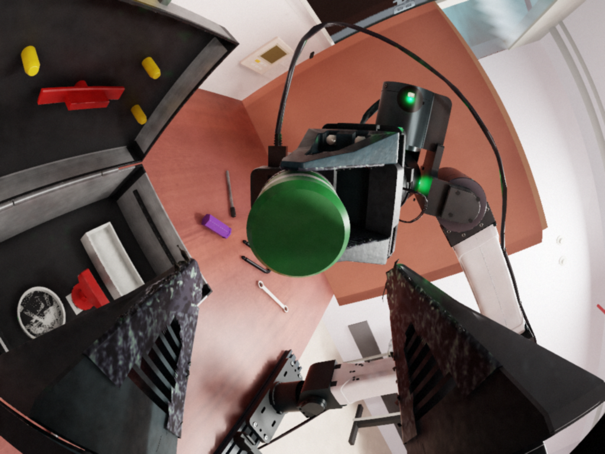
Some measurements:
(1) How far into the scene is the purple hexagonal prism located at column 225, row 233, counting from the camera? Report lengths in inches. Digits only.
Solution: 22.5
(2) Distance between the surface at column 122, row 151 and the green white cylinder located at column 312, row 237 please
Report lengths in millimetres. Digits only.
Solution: 259
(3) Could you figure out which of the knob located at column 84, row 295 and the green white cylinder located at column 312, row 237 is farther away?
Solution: knob
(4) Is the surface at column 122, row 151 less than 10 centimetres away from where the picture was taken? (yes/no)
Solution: no
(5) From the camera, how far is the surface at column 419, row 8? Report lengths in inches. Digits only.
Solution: 25.8
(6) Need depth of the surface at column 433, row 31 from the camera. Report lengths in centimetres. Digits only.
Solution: 66.6
